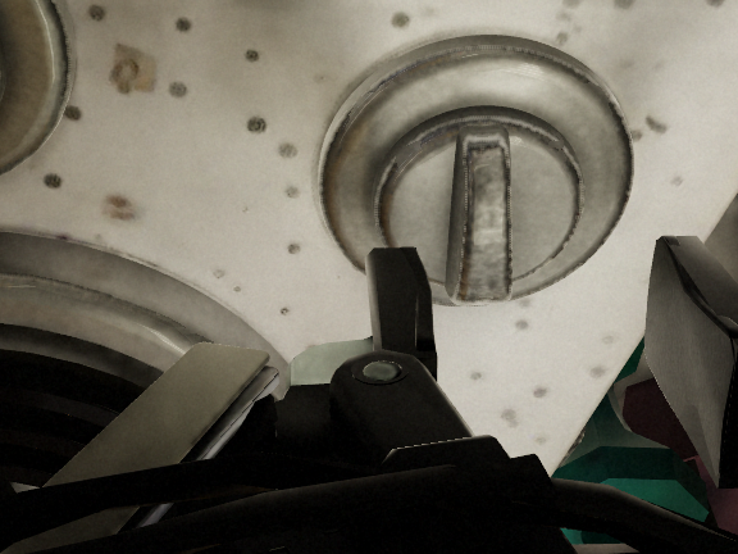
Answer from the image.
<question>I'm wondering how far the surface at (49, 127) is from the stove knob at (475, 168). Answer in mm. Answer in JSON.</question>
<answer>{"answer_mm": 68}</answer>
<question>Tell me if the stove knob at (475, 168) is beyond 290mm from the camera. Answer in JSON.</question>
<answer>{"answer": false}</answer>
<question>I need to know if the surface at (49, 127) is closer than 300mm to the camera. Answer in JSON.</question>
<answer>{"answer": true}</answer>
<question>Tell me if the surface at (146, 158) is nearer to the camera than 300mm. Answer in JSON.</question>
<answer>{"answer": true}</answer>
